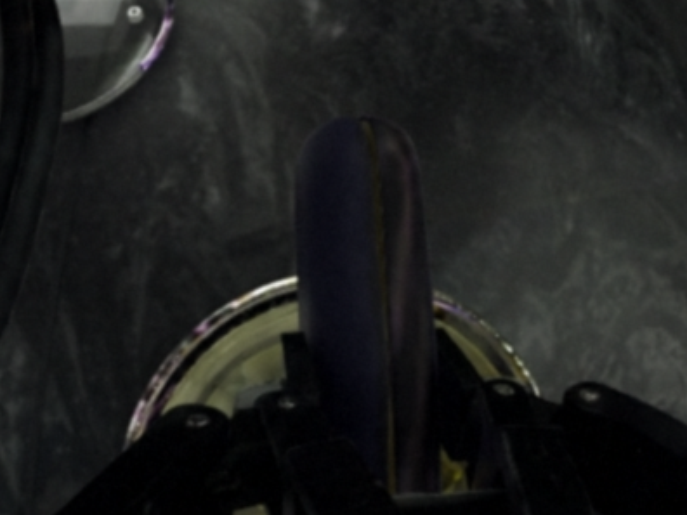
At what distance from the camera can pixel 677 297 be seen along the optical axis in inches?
14.54

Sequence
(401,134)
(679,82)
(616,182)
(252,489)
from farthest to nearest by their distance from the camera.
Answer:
(679,82) → (616,182) → (401,134) → (252,489)

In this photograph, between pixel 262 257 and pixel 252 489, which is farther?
pixel 262 257

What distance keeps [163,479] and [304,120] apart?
11.56 inches

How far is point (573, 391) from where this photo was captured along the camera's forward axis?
0.12 metres

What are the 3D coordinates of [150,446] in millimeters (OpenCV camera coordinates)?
(-34, 34, 101)

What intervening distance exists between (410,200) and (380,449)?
0.06 metres

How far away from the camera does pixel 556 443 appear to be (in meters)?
0.10

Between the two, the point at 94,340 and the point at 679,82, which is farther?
the point at 679,82

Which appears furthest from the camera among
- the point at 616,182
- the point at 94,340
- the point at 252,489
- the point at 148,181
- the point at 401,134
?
the point at 616,182

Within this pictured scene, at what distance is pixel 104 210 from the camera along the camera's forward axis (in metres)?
0.33

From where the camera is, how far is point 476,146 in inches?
14.64

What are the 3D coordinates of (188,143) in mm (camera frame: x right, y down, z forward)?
(-92, -69, 346)

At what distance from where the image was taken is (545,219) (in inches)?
14.45

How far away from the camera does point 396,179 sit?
0.15 metres

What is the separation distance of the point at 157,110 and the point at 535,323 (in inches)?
10.41

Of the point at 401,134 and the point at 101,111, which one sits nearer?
the point at 401,134

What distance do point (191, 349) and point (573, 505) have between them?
17.4 centimetres

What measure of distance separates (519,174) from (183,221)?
21.1cm

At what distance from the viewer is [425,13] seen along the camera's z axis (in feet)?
1.29

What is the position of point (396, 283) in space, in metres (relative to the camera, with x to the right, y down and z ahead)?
(0.013, 0.006, 0.147)

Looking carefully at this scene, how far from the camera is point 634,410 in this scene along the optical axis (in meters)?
0.12

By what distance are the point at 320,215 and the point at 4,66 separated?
93mm
